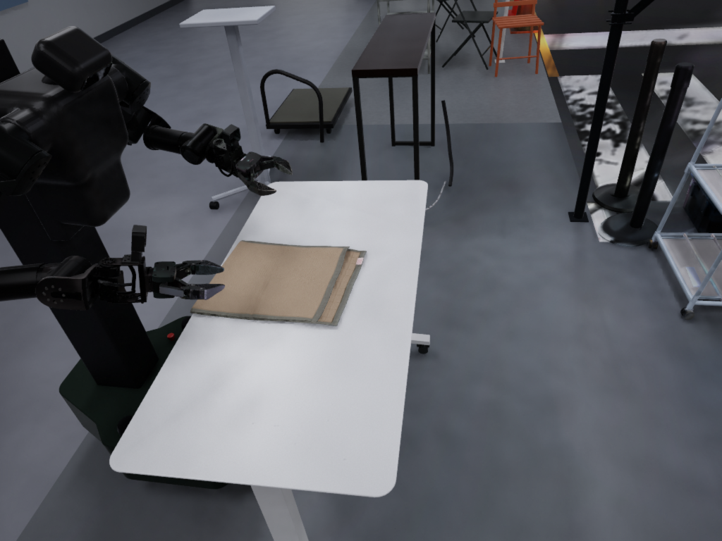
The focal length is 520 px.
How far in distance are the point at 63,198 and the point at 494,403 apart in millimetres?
1635

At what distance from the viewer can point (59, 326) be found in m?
2.649

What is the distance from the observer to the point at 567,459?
185.1 cm

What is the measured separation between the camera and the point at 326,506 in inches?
70.37

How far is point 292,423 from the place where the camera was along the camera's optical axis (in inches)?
44.05

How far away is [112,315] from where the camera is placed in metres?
1.683

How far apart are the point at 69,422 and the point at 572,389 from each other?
2.048 m

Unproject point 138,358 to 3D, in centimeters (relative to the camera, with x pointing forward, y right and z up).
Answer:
(182.6, -77.4, -30.6)

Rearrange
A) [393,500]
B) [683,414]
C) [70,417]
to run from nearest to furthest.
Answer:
[393,500]
[683,414]
[70,417]

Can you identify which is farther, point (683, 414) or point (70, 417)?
point (70, 417)

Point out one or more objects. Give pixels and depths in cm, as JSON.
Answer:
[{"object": "rack", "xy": [707, 280], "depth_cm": 220.0}, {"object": "brown fabric", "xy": [303, 272], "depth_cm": 151.4}]

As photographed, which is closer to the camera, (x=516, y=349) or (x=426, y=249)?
(x=516, y=349)

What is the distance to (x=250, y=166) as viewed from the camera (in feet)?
5.175

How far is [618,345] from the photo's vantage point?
7.365 ft

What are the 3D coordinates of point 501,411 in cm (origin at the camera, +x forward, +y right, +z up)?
(203.0, 54.4, -54.7)

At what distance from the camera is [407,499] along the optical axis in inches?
70.20

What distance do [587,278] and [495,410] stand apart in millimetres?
967

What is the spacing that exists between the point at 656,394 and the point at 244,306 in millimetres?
1630
